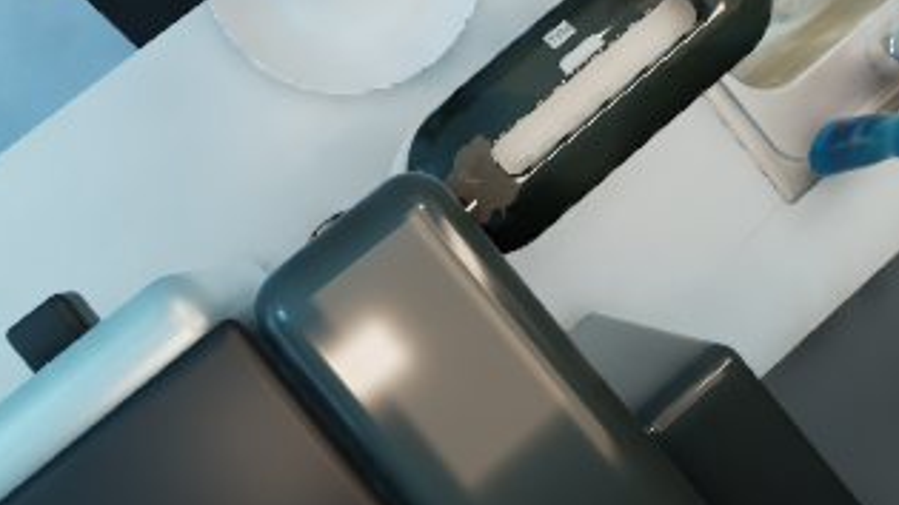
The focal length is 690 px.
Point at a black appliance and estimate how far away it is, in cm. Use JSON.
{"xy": [489, 366], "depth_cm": 34.3}
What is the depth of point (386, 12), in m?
0.657
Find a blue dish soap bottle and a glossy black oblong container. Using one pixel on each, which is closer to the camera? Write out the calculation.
Blue dish soap bottle: pixel (897, 135), depth ≈ 57.4 cm
Glossy black oblong container: pixel (506, 98), depth ≈ 47.9 cm
Compare the depths: 47.9 < 57.4
Closer: glossy black oblong container
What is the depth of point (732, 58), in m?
0.501
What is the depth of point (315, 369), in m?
0.339
